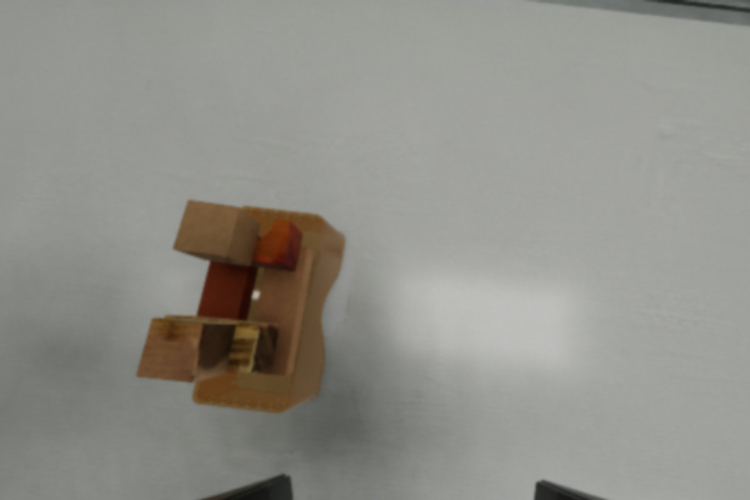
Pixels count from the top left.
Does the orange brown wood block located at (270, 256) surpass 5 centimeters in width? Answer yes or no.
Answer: No
